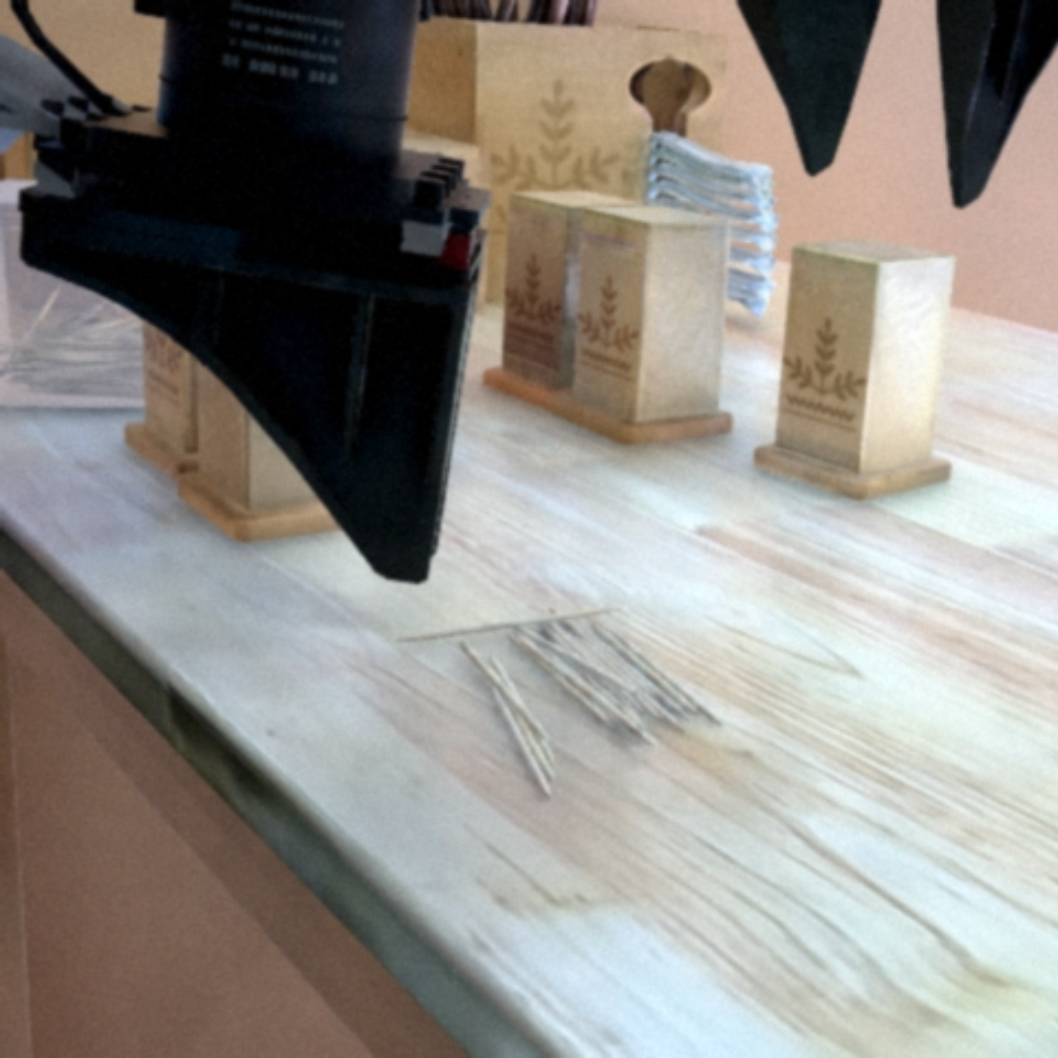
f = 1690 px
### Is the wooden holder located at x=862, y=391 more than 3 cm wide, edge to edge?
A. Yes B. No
A.

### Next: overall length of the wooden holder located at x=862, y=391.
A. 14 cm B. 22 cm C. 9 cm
C.

